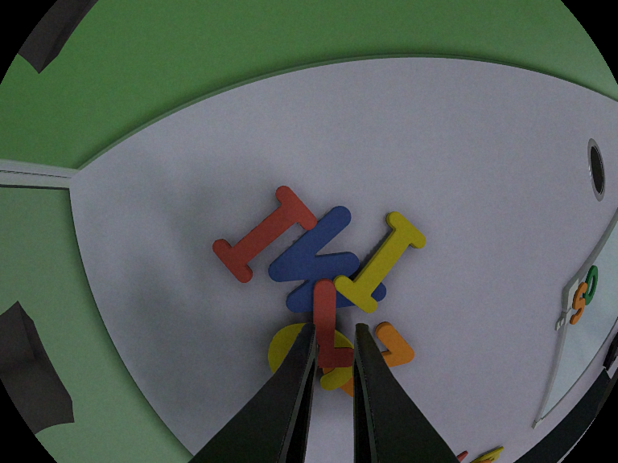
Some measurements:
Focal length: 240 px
Say the depth of the surface at (325, 357).
1) 9.7 cm 2) 6.0 cm
1)

In terms of distance to the camera, which is greater: the surface at (389, 338) or the surface at (249, 405)?
1) the surface at (249, 405) 2) the surface at (389, 338)
2)

How much further from the camera does the surface at (319, 328) appear to be than the surface at (306, 405)? Measure in cm.
2.4 cm

the depth at the surface at (278, 364)?
1) 23.7 cm 2) 6.8 cm 3) 10.3 cm 4) 15.6 cm
3)

Tell me the distance from the viewpoint to the surface at (311, 310).
1) 10.2 cm 2) 5.2 cm
1)

Give me the direct distance from the surface at (319, 328) to the surface at (311, 310). Measure in cm.
0.9 cm

